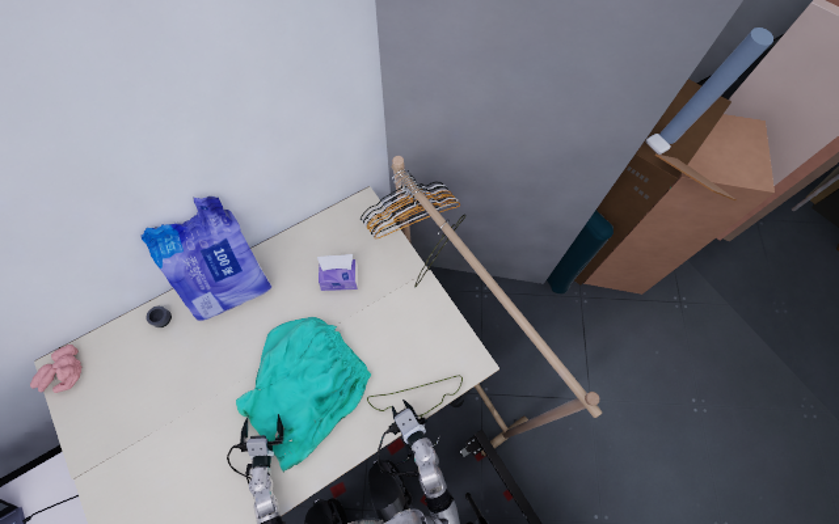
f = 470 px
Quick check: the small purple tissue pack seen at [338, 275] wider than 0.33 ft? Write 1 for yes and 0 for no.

1

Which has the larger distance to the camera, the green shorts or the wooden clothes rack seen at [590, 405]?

The green shorts

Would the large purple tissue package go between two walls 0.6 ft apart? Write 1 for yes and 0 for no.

0

